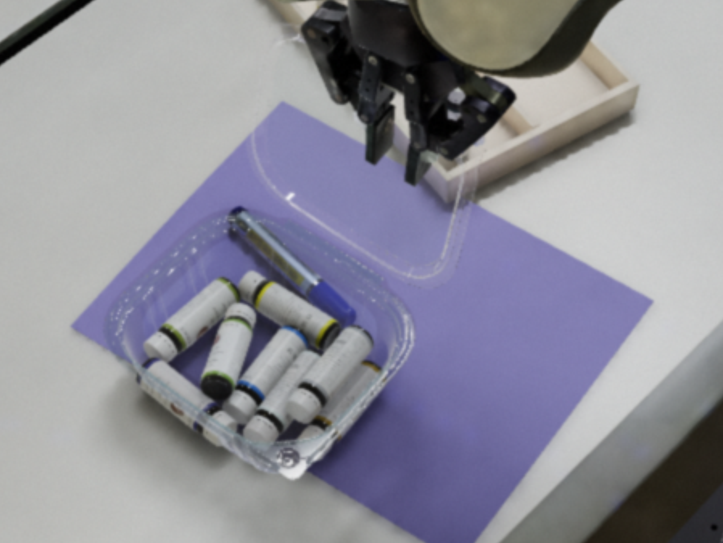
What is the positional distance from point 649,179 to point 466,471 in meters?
0.297

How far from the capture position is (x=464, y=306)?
1362 millimetres

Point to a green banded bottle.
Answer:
(237,347)

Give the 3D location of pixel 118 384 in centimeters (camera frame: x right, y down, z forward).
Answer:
(-16.9, 7.8, 131.8)

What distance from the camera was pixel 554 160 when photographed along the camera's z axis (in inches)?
57.05

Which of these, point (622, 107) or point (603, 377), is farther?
point (622, 107)

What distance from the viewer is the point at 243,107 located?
1475 mm

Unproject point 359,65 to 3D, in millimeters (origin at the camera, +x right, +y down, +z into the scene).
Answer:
(-1, -125, 1154)

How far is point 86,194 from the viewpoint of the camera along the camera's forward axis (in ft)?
4.656

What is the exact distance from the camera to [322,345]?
131.8cm

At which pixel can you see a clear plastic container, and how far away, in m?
(229, 236), 1.316 m

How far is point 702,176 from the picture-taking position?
1443mm

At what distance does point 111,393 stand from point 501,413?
0.270 meters

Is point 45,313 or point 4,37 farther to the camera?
point 4,37

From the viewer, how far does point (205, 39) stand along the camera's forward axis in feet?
4.979

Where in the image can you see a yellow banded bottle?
[271, 302]

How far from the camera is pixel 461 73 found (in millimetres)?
1079

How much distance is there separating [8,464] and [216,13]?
0.443 metres

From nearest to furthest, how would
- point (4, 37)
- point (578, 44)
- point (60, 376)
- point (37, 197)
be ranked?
1. point (578, 44)
2. point (60, 376)
3. point (37, 197)
4. point (4, 37)

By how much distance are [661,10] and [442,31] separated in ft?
2.323
